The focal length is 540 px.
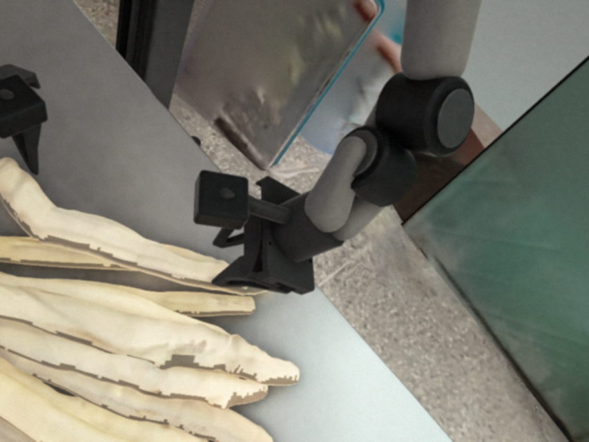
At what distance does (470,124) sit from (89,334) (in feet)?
1.236

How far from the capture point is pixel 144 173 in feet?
2.105

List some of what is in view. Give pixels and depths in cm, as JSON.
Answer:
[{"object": "white dough rope", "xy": [92, 317], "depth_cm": 48.7}]

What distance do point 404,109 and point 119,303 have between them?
0.322 m

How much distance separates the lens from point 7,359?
0.485 m

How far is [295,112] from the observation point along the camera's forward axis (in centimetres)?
165.6

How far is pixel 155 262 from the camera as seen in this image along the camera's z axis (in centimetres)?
54.4

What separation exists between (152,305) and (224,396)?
0.376ft

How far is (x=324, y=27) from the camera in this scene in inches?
58.72

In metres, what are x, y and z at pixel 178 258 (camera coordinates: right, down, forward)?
(-0.121, 0.039, 0.560)

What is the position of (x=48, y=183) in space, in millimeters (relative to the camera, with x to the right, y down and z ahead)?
(-273, -42, 594)

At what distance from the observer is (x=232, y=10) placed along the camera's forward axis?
1.606 metres

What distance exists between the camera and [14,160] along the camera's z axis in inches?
22.48

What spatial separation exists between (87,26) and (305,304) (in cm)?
46.7

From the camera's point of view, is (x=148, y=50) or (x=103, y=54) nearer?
(x=103, y=54)

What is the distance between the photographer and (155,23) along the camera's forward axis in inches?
41.91
